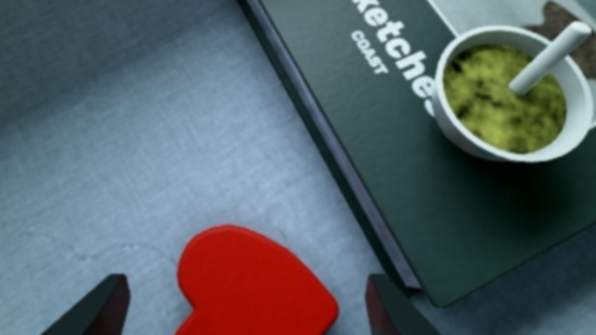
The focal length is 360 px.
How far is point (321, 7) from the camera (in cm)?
13.7
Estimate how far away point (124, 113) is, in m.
0.159
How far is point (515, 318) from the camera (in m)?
0.129
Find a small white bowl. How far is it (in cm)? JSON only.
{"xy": [492, 106], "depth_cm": 10.1}
